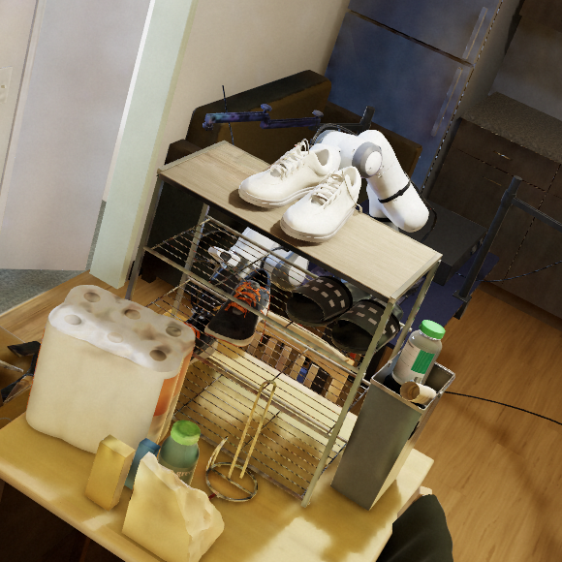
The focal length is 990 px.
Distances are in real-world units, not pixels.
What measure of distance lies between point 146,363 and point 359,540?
0.67 meters

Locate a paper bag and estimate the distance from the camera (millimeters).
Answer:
[172, 538], 2074 millimeters

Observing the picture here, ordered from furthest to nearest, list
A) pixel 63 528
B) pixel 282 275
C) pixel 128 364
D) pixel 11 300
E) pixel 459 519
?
pixel 11 300, pixel 459 519, pixel 63 528, pixel 282 275, pixel 128 364

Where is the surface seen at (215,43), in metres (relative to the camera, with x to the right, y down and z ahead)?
(-0.270, -0.980, 4.078)

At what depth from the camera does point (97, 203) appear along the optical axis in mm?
4209

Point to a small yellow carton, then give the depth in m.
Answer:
[99, 487], 2.168 m

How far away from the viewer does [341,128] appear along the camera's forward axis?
9.738 feet

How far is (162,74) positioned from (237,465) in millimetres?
1960

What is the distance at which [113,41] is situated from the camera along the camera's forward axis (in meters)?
3.82

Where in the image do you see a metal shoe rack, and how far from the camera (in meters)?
(366, 262), 2.186 meters

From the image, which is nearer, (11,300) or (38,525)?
(38,525)

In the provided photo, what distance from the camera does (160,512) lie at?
2.07 m

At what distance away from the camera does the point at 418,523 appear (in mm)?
2351

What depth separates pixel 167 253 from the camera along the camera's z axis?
4327 millimetres

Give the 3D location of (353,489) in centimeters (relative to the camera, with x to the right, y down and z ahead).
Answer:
(17.9, 51.6, 244.2)

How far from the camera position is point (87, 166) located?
4.08 metres

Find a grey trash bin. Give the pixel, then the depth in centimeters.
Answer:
(380, 459), 236.8 centimeters

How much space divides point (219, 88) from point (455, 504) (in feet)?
6.59

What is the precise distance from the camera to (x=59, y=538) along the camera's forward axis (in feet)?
9.76

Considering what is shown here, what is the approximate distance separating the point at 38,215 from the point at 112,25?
863mm

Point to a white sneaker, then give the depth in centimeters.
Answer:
[278,186], 226.0 centimeters

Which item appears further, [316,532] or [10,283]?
[10,283]
